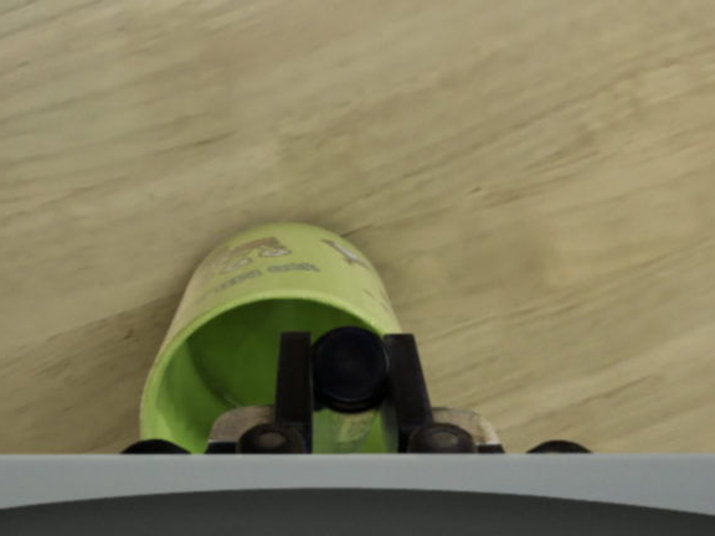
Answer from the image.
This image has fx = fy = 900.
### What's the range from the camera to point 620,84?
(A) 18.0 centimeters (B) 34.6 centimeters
B

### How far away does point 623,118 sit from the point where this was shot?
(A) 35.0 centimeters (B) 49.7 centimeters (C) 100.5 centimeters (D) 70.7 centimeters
A

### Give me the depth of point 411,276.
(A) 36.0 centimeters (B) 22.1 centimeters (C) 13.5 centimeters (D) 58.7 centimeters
A

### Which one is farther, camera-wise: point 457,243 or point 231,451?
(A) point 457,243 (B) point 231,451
A

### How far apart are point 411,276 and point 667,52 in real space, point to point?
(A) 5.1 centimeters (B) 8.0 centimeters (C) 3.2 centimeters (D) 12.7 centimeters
D

